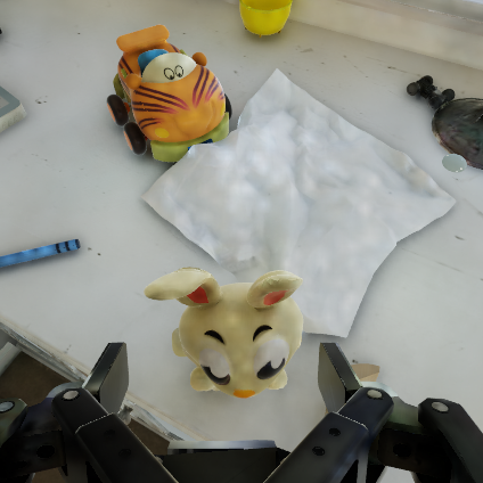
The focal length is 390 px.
| the orange toy car at pixel 160,75 sideways correction | 5 cm left. |
| the surface at 124,40 sideways correction | 9 cm left. |
| the yellow bowl at pixel 259,0 sideways correction | 4 cm right. |
| the surface at 474,289 sideways correction | 18 cm right. |
| end-effector offset to the white crumpled sheet at pixel 243,188 | 1 cm right, 6 cm up and 14 cm forward. |
| gripper line to the orange toy car at pixel 160,75, vertical (wrist cam) | 15 cm up. |
